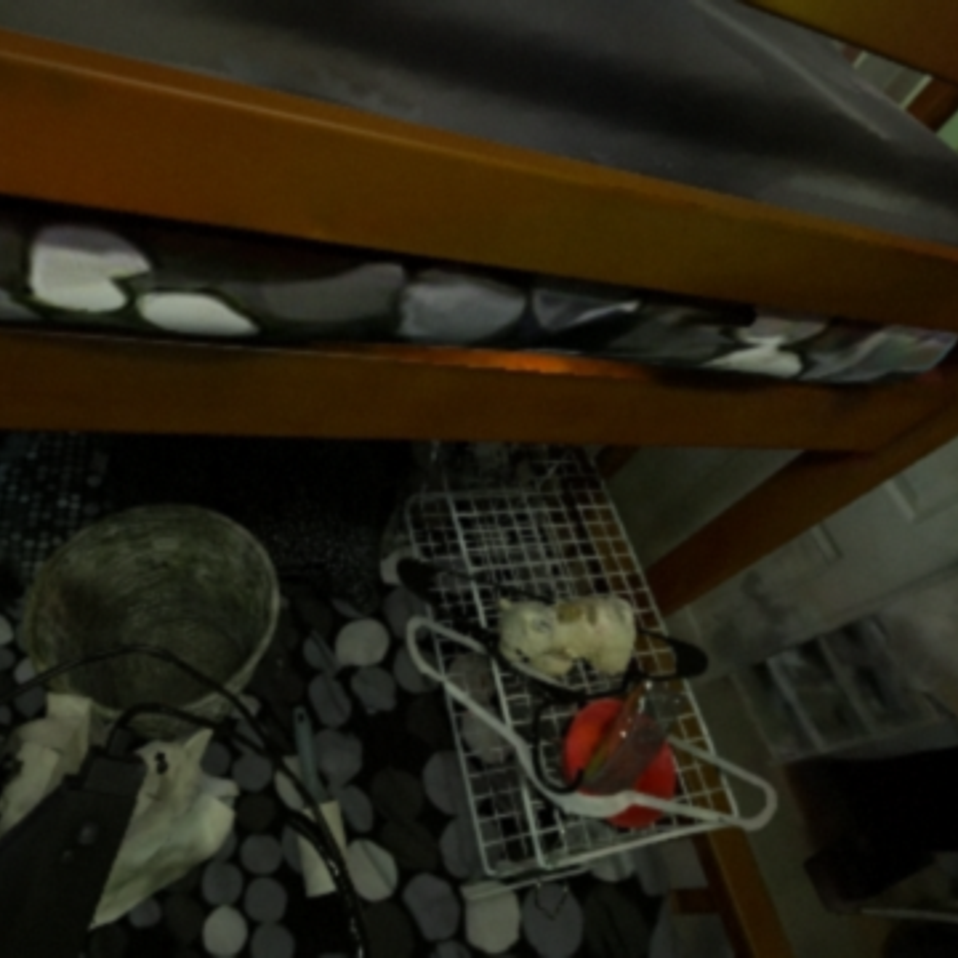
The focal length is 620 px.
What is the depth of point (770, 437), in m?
0.625
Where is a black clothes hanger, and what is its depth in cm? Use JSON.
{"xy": [693, 666], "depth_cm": 77.4}
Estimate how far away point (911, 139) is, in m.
0.512
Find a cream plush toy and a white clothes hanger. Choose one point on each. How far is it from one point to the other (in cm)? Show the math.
Cream plush toy: at (552, 632), depth: about 66.9 cm
White clothes hanger: at (592, 804), depth: about 61.2 cm
Gap across the image: about 15.9 cm
Depth gap = 66.9 - 61.2 = 5.7 cm
Straight-line distance = sqrt(gap across the image^2 + depth gap^2) = sqrt(15.9^2 + 5.7^2) = 16.9 cm
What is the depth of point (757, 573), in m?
1.768
